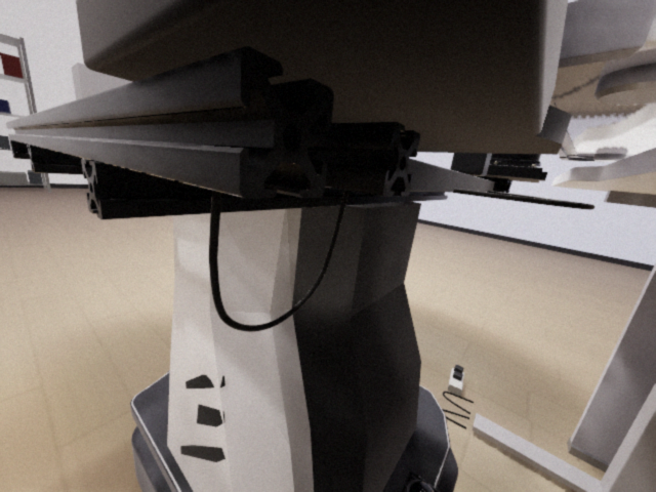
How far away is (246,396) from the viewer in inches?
13.67

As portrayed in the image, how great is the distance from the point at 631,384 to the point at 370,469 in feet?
2.56

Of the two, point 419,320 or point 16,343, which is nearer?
point 16,343

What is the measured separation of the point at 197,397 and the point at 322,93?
0.47m

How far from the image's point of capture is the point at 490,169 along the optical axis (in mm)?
441

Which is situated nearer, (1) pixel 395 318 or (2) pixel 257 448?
(2) pixel 257 448

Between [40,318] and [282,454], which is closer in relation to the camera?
[282,454]

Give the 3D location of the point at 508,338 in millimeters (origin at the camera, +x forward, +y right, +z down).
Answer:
(1340, 929, 477)

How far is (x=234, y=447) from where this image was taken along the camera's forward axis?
347 millimetres

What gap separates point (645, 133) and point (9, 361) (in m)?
1.56

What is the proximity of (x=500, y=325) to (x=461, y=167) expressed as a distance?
4.937 ft

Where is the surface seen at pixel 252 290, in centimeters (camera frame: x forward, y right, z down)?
(34.8, -10.1, 6.0)

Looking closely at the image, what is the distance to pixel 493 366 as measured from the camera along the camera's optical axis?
1118 millimetres

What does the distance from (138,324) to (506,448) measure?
55.59 inches

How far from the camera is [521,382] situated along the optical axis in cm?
104.0

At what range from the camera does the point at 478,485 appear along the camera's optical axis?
0.67 meters

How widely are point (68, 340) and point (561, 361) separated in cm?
208.6

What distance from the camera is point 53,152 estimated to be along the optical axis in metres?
0.31

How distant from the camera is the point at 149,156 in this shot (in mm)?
87

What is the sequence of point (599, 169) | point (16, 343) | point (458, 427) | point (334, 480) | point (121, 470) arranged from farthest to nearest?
1. point (16, 343)
2. point (458, 427)
3. point (121, 470)
4. point (334, 480)
5. point (599, 169)

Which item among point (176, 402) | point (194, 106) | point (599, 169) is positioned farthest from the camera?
point (176, 402)

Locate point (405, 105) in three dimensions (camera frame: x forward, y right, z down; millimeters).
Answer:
(83, 25, -45)

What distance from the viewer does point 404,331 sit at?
49.5 centimetres
